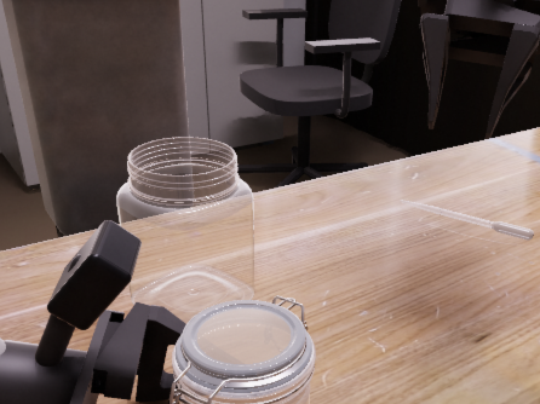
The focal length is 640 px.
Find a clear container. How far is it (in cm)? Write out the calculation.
Location: (220, 361)
Edges: (171, 389), (309, 399)
Size in the image = √((309 − 171)² + (399 − 389)²) = 138 px
True size ≈ 8.0 cm
Distance = focal length × true size ÷ size in the image = 640 × 8.0 ÷ 138 = 37.1 cm
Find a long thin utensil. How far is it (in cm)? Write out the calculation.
Location: (509, 228)
Edges: (400, 200), (532, 235)
Size in the image = √((532 − 400)² + (235 − 200)²) = 137 px
True size ≈ 15.2 cm
Distance = focal length × true size ÷ size in the image = 640 × 15.2 ÷ 137 = 71.0 cm
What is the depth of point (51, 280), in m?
0.56
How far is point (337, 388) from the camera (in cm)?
46.1
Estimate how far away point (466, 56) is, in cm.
52.8
